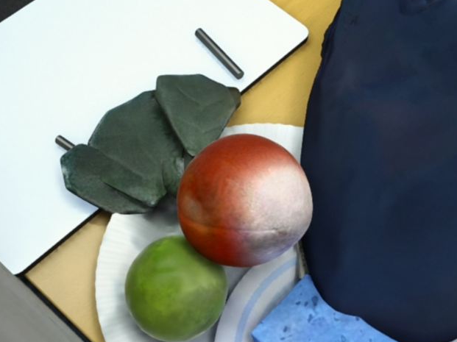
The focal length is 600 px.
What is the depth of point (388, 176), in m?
0.365
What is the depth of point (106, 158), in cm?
42.4
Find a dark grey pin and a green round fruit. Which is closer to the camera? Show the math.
Dark grey pin: at (213, 49), depth ≈ 48.5 cm
Green round fruit: at (174, 279), depth ≈ 34.4 cm
Depths: 34.4 < 48.5
Closer: green round fruit
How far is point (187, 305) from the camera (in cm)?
34.4
